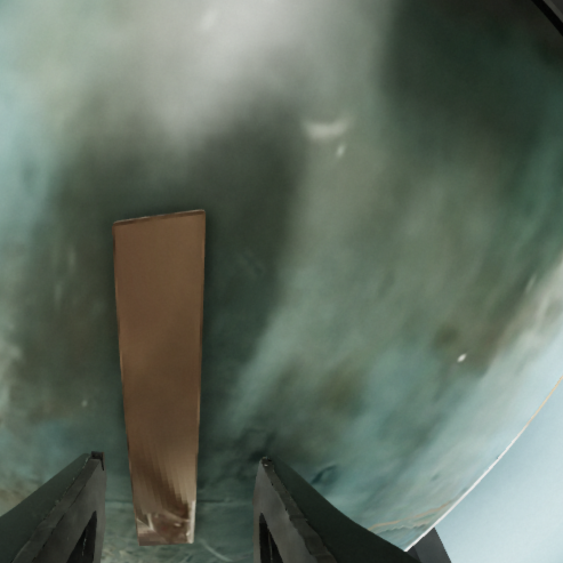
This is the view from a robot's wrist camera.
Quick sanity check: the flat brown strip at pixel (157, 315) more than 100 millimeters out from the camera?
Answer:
nope
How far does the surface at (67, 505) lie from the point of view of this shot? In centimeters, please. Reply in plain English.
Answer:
The z-distance from the camera to the surface at (67, 505) is 5.6 centimeters.
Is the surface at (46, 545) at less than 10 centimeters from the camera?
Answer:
yep
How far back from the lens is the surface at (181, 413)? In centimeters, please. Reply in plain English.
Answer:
From the viewpoint of this photo, the surface at (181, 413) is 9.2 centimeters away.
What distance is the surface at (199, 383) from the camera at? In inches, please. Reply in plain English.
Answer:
Looking through the camera, the surface at (199, 383) is about 3.6 inches away.
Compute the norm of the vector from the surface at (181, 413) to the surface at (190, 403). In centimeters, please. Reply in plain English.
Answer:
The surface at (190, 403) lies at a distance from the surface at (181, 413) of about 0.4 centimeters.
